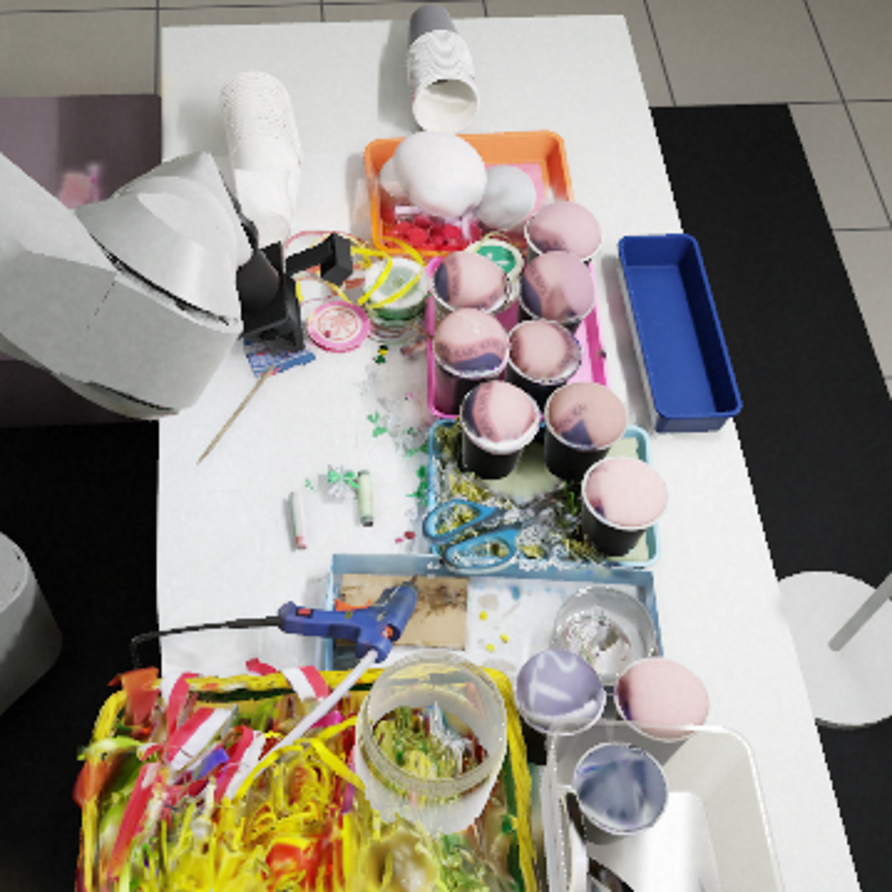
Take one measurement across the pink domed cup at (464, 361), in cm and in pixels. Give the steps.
Physical span ≈ 7.0 cm
Edges: (434, 361), (506, 361)
Span in pixels = 506 - 434 = 72 px
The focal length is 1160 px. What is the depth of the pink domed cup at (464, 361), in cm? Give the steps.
Distance from the camera = focal length * physical span / span in pixels = 1160 * 7.0 / 72 = 112.8 cm
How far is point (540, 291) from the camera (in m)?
1.156
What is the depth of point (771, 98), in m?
2.034
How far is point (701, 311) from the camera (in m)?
1.265
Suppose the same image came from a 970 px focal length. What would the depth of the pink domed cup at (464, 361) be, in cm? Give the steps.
Distance from the camera = focal length * physical span / span in pixels = 970 * 7.0 / 72 = 94.3 cm
